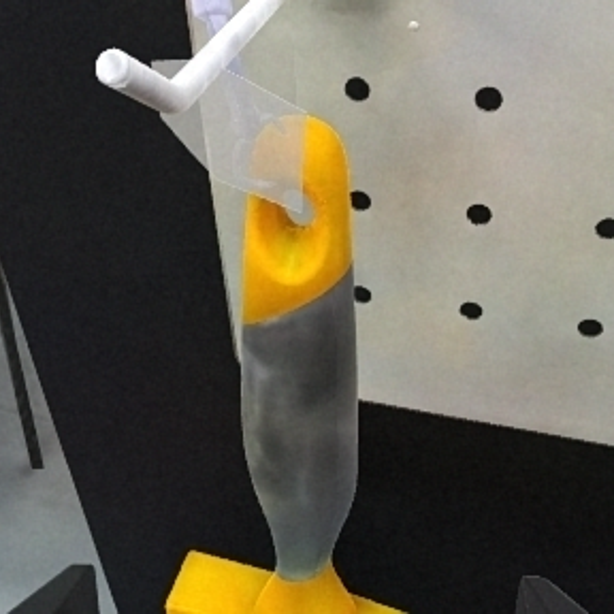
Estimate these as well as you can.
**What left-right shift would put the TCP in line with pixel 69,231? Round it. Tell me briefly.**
0.08 m to the left, more or less.

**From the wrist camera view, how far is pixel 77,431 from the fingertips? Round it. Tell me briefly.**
About 0.27 m from pixel 77,431.

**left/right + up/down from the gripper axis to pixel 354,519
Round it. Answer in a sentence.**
The alignment correction needed for pixel 354,519 in the gripper frame is 0.02 m to the right and 0.14 m down.

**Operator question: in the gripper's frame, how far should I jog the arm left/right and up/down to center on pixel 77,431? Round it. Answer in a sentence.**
The gripper should go 0.10 m to the left and 0.11 m down.

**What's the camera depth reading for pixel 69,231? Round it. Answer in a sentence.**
The camera is 0.30 m from pixel 69,231.

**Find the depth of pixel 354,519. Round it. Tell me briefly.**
Roughly 0.35 m from the viewpoint.

